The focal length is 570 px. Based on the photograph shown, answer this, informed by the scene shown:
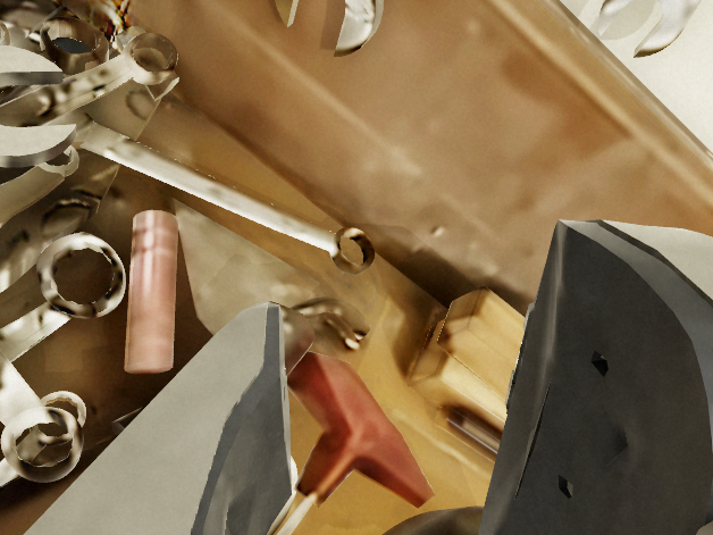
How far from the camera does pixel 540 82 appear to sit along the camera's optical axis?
23.9cm

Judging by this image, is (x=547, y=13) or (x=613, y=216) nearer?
(x=547, y=13)

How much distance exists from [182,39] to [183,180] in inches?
3.01

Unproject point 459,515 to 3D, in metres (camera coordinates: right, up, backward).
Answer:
(0.043, -0.103, -0.240)

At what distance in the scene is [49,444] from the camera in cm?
20.6

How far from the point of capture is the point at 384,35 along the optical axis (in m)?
0.249

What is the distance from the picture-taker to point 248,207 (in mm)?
283

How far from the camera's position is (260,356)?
0.207 feet

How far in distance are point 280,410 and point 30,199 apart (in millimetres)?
204

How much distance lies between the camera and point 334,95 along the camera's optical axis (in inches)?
10.98

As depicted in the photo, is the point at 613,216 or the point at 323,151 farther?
the point at 323,151

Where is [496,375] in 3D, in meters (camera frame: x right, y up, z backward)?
(0.068, -0.052, -0.277)

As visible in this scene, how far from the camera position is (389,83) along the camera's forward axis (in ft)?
0.865

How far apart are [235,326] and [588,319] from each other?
0.039m

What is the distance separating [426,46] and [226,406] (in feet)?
0.727

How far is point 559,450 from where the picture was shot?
61 mm
